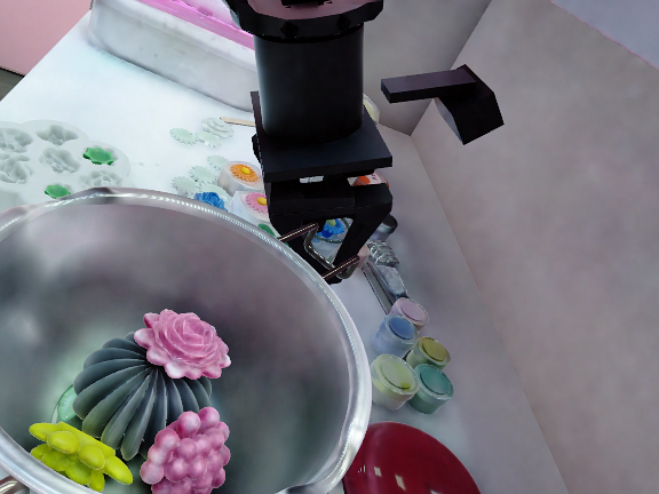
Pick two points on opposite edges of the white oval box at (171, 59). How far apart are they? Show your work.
Physical size ~ 5.0 cm
Edges: (163, 77), (181, 39)
Size in the image = sqrt((181 - 163)**2 + (77 - 39)**2) = 42 px
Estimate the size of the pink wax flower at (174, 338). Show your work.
Physical size ~ 3.7 cm
Edges: (144, 317), (220, 372)
Size in the image = sqrt((220 - 144)**2 + (372 - 317)**2) = 94 px
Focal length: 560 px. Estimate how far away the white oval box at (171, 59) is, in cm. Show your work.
Distance from the camera = focal length * physical size / size in the image = 560 * 5.0 / 42 = 66.7 cm
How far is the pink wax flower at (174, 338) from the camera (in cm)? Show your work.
Distance from the camera = focal length * physical size / size in the image = 560 * 3.7 / 94 = 22.0 cm
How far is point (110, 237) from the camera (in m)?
0.234
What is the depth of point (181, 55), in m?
0.638
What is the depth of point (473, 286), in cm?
56.9
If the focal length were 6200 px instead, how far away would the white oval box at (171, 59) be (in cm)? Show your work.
Distance from the camera = focal length * physical size / size in the image = 6200 * 5.0 / 42 = 738.1 cm
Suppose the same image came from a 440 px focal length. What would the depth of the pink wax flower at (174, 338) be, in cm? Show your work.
Distance from the camera = focal length * physical size / size in the image = 440 * 3.7 / 94 = 17.3 cm
